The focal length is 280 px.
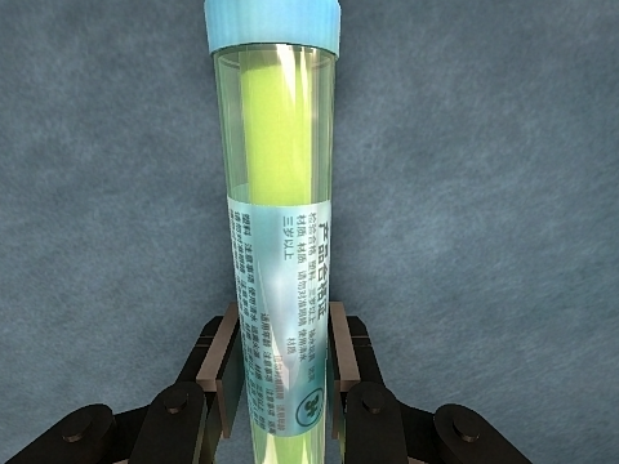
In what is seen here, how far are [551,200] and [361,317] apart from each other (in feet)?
0.267

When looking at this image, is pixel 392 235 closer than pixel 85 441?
No

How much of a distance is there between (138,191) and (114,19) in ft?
0.167

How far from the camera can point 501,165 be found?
98 mm

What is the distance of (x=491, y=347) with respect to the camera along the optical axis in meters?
0.125

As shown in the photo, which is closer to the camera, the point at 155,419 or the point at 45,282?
the point at 155,419

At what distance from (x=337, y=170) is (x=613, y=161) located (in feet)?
0.307

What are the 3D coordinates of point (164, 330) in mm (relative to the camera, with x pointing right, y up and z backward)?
(-62, -42, -121)

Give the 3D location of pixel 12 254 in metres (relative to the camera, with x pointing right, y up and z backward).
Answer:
(-0.114, -0.009, -0.108)

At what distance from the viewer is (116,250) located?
10.8 centimetres

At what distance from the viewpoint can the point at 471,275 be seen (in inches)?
4.43

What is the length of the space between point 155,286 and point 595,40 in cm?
16.9

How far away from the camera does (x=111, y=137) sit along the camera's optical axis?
9.3 cm

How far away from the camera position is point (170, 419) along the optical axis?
0.061 metres

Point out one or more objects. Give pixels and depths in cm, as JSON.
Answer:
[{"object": "blue yellow toy", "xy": [280, 70], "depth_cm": 5.7}]

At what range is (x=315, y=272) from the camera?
0.077 m

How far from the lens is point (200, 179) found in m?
0.099

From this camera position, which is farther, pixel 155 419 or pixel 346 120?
pixel 346 120
